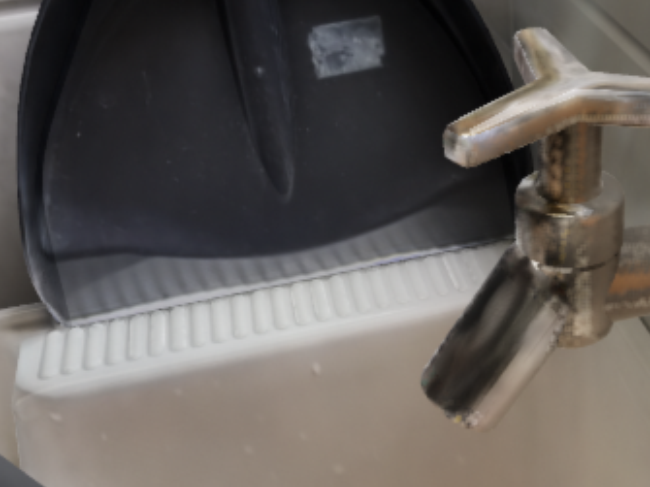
Input: Could you estimate how far the spot at column 165, row 127 is from the camera (cm)? Roughly is fine. Spell it out.
Output: fifty-one centimetres
Input: The spot at column 177, row 231 — depth (cm)? Roughly is fine. Spell it out.
Output: fifty-one centimetres
Input: Tell me how far into the scene the chrome tap at pixel column 575, row 293 sits, measured from the camera. Give it in cm. Roughly is fine. Spell it out.
Output: twenty-one centimetres
Input: If you measured straight from the dark dustpan at pixel column 224, row 66 to the chrome tap at pixel column 575, row 293 with a ruler, what would you get (cm)? Roughly is fine. Spell it out.
Output: thirty-three centimetres
Input: Say whether the tap handle at pixel column 559, row 99 is located less than 9 centimetres from the camera that shot this. (yes/no)
Output: no
